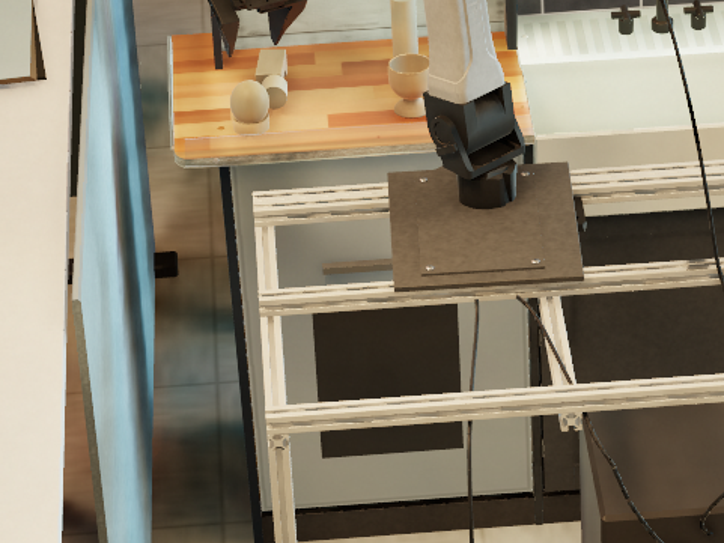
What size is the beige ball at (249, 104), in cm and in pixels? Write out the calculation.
True size ≈ 4.7 cm
Edges: (249, 80), (249, 122)
Size in pixels = 122 − 80 = 42 px
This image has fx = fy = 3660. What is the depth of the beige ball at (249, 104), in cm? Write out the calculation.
Depth = focal length × true size ÷ size in pixels = 3660 × 4.7 ÷ 42 = 409.6 cm
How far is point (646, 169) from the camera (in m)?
3.834
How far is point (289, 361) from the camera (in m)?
4.174
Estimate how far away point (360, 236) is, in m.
4.092
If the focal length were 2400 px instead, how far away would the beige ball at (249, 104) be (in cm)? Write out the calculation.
Depth = focal length × true size ÷ size in pixels = 2400 × 4.7 ÷ 42 = 268.6 cm
